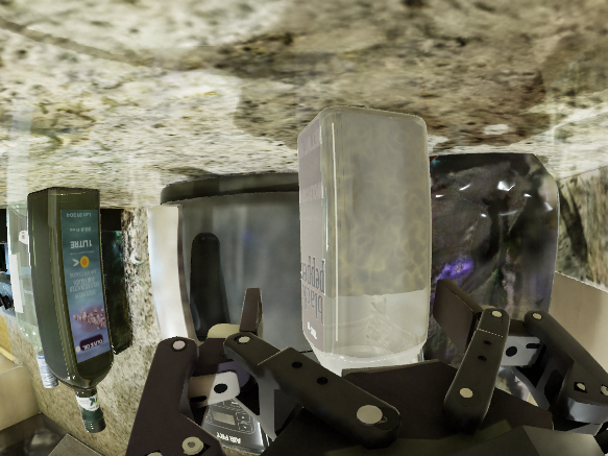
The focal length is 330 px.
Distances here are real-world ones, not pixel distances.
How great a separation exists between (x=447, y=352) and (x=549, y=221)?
0.137 m

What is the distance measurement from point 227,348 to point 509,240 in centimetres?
22.5

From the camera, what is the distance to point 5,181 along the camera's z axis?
0.205 m

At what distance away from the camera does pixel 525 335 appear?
0.106 metres

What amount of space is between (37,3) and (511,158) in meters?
0.260

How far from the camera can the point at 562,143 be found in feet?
0.532

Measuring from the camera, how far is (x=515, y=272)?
0.735 feet

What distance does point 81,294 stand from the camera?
0.299 metres

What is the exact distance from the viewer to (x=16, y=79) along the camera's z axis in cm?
6.9

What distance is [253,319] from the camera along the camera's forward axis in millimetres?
121

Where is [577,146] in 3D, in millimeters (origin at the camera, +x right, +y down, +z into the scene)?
(180, -57, 163)

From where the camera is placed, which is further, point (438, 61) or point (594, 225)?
point (594, 225)

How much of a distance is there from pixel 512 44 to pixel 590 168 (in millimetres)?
253

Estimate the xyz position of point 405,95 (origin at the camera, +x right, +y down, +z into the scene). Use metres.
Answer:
(0.040, -0.053, 0.121)

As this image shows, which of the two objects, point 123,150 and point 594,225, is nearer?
point 123,150

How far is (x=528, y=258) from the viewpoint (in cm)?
21.6

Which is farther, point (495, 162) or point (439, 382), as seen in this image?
point (495, 162)

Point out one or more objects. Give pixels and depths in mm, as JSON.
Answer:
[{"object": "dark green oil bottle", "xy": [80, 349], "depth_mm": 288}, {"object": "translucent container", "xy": [368, 196], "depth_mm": 136}]
